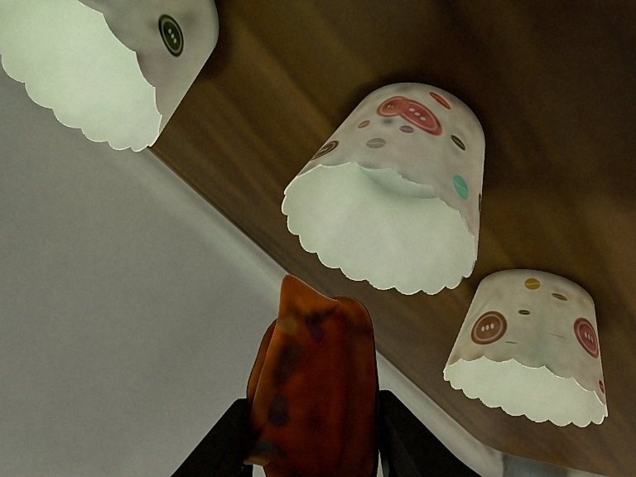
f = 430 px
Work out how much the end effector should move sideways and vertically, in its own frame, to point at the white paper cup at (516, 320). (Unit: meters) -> Move 0.081 meters to the right and 0.013 meters down.
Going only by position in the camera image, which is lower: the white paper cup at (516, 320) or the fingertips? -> The fingertips are lower in the camera image.
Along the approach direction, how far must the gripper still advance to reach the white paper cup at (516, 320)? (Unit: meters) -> 0.059 meters from the fingertips.
